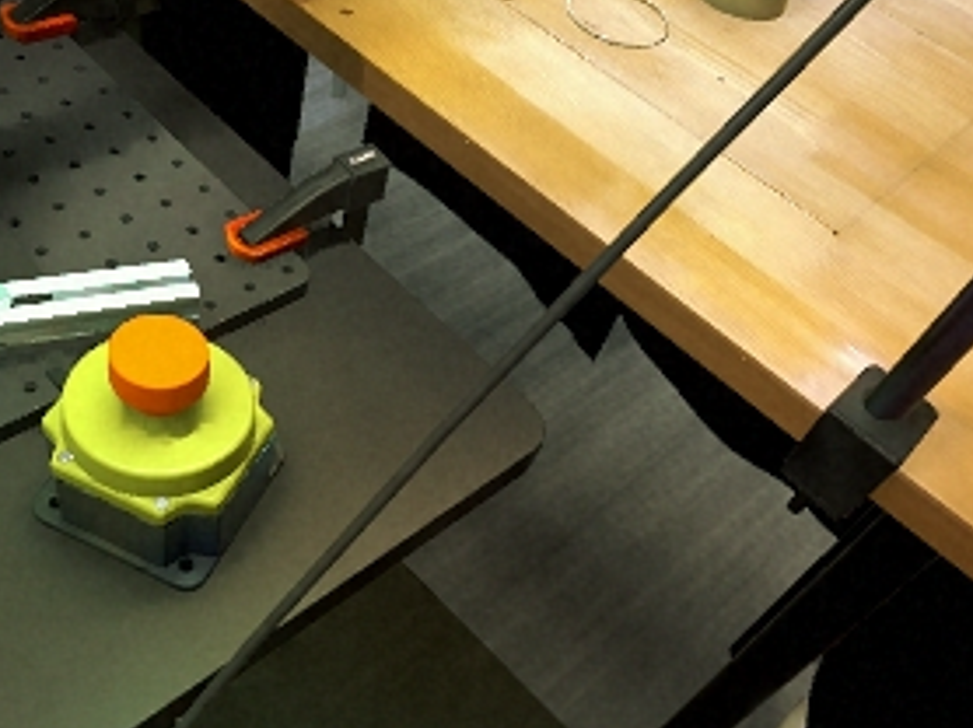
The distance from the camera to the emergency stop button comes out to 408 mm.
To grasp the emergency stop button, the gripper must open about 100 mm.
